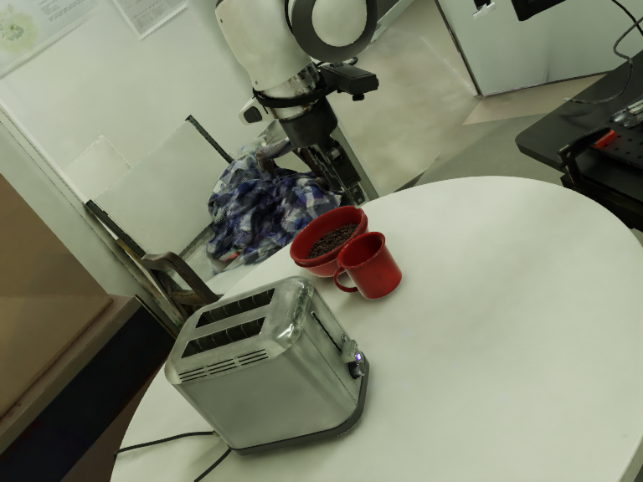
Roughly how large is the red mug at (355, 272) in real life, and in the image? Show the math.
Actual size ≈ 11.2 cm
Endpoints: (335, 283), (392, 255)
Apparent size = √((392 - 335)² + (283 - 255)²) = 64 px
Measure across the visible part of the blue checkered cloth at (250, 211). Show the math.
Actual size ≈ 37.5 cm
Endpoints: (215, 257), (285, 168)
Apparent size = √((285 - 215)² + (257 - 168)²) = 113 px
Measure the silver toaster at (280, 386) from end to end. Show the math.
Actual size ≈ 24.7 cm
Endpoints: (217, 301), (320, 440)
Apparent size = √((320 - 217)² + (440 - 301)²) = 173 px
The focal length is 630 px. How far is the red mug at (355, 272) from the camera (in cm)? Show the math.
Distance from the camera = focal length · actual size / apparent size = 630 · 11.2 / 64 = 110.2 cm
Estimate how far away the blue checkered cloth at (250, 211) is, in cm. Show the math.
Distance from the camera = focal length · actual size / apparent size = 630 · 37.5 / 113 = 209.1 cm
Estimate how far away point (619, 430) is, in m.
0.668
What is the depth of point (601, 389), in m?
0.718
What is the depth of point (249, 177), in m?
2.008
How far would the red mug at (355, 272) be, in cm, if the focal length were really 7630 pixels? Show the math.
Distance from the camera = focal length · actual size / apparent size = 7630 · 11.2 / 64 = 1335.2 cm
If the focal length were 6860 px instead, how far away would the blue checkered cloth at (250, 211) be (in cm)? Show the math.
Distance from the camera = focal length · actual size / apparent size = 6860 · 37.5 / 113 = 2276.5 cm
